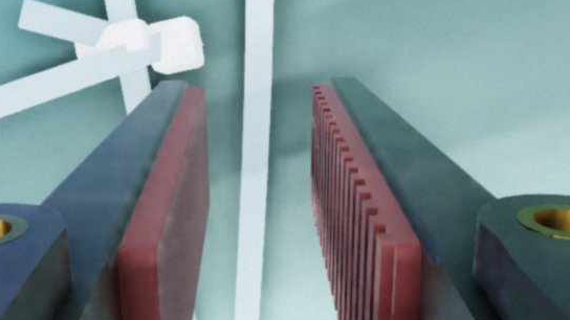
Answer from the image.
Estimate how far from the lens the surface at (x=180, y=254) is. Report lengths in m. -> About 0.075m.
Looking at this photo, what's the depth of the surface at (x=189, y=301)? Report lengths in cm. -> About 8.4cm.
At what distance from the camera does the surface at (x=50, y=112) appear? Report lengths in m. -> About 0.136m.
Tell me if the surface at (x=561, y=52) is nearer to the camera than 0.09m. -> No.
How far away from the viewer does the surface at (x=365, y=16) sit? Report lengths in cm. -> About 13.6cm.
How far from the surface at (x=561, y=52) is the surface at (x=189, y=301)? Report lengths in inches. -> About 3.5in.
